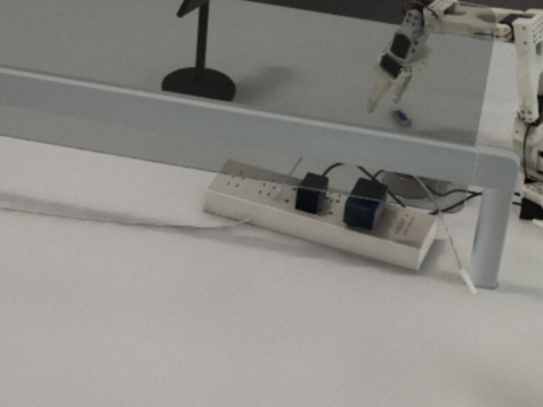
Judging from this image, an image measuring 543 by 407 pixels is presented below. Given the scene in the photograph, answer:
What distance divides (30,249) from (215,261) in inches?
9.42

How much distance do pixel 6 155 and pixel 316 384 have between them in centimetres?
60.9

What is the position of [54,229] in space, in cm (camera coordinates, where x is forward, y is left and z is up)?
(237.2, 28.5, -3.4)

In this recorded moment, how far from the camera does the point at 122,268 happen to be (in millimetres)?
2317

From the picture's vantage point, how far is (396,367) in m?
2.202

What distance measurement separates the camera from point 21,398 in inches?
82.73

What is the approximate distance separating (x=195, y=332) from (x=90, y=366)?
0.474 feet

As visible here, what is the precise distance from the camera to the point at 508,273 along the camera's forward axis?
237.5 centimetres

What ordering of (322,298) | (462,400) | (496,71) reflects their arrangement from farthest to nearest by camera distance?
(496,71) > (322,298) > (462,400)

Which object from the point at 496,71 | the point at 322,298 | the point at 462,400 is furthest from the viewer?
the point at 496,71

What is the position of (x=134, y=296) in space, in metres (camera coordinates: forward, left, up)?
(2.271, 0.172, -0.117)

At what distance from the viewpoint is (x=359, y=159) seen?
2.266 metres

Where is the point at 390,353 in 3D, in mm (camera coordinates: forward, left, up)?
(2222, -146, -184)

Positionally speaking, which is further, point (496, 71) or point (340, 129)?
point (496, 71)

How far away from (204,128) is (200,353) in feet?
0.956

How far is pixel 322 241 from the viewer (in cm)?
238.5

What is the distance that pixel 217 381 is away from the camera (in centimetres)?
215.4

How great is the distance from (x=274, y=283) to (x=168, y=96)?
10.81 inches

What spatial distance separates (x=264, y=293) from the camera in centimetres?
229.9

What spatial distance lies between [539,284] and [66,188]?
2.107ft

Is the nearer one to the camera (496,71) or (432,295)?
(432,295)

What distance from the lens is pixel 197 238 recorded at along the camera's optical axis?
2381 millimetres
